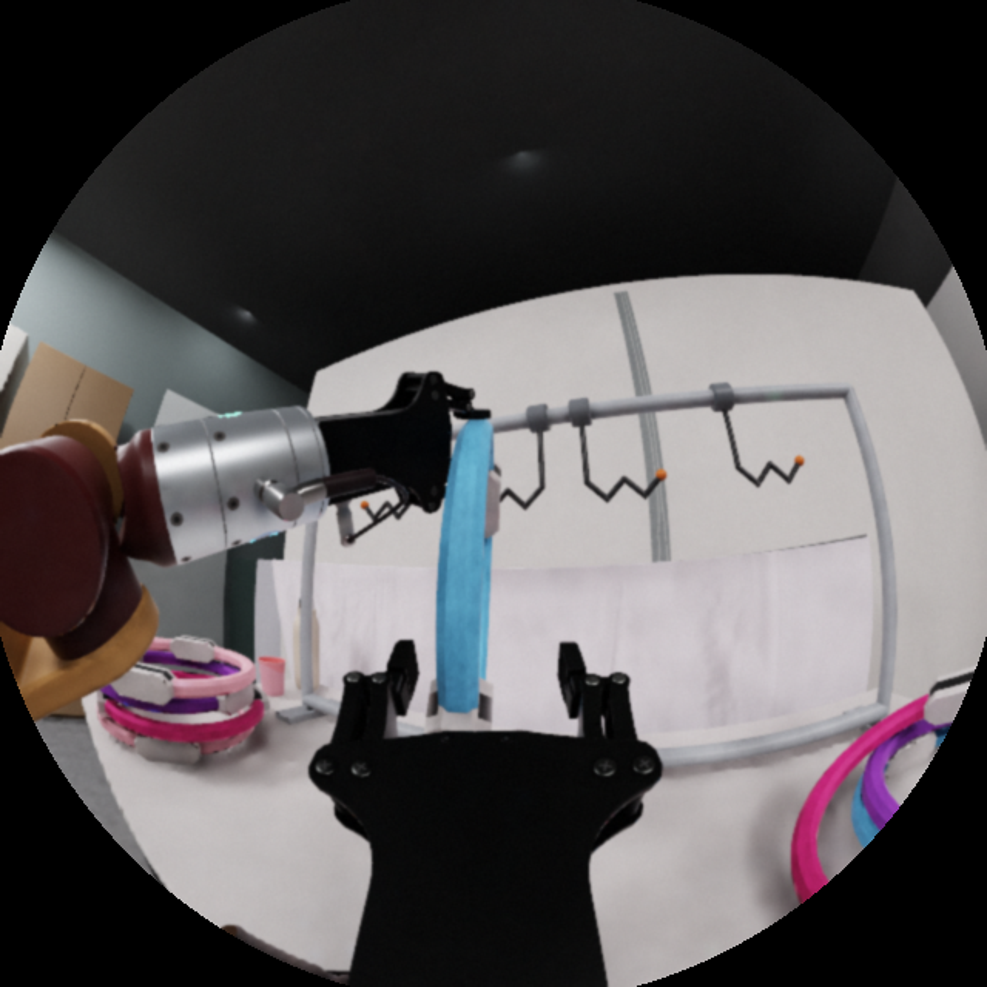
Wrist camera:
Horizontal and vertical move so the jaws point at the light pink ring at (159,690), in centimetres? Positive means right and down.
(-37.4, 16.8)
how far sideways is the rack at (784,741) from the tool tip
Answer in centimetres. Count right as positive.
35.9
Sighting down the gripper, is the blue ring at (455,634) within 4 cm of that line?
Yep.
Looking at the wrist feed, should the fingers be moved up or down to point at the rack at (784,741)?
down
